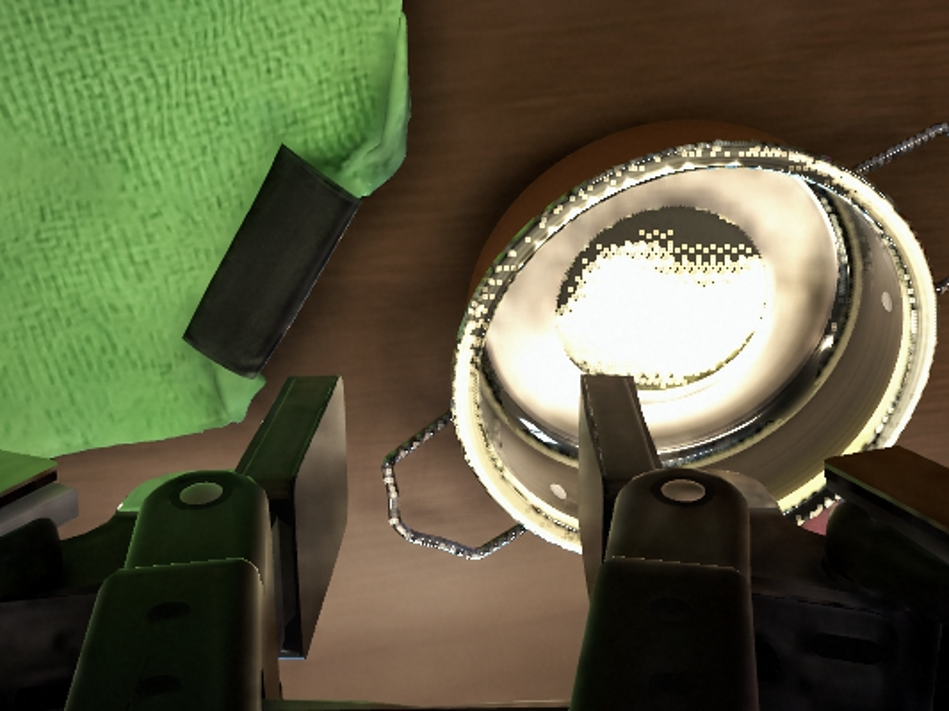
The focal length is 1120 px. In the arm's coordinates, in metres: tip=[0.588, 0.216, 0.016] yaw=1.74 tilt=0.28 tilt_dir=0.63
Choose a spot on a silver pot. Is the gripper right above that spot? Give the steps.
Silver pot: at (681, 257)
Where the gripper would land: (418, 185)
Gap right in the picture ≈ 0.057 m
Gap up in the picture ≈ -0.019 m
Picture right, in the arm's axes = (cos(yaw), sin(yaw)) = (cos(1.74), sin(1.74)) = (-0.168, 0.986)
Picture up, in the arm's axes = (-sin(yaw), cos(yaw)) = (-0.986, -0.168)
Move = gap right · picture right + gap up · picture up = 0.057 · (-0.168, 0.986) + (-0.019) · (-0.986, -0.168) = (0.009, 0.059) m
Goal = tip + move = (0.588, 0.216) + (0.009, 0.059) = (0.597, 0.275) m
Length of the move = √(0.009² + 0.059²) = 0.060 m
Lined up (within 0.02 m)? 0.060 ≥ 0.02, so no
